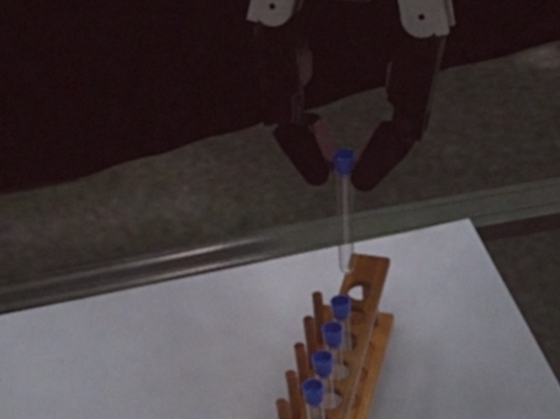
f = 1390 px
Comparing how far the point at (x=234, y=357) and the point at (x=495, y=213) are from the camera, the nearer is the point at (x=234, y=357).
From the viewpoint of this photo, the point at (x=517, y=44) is 2.5 m away.
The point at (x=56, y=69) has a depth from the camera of 2.2 m.
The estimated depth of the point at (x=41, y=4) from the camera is 2.1 m.
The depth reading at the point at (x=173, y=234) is 2.2 m.
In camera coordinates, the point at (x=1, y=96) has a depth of 2.2 m.
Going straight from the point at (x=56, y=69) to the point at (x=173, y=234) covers 0.3 m.
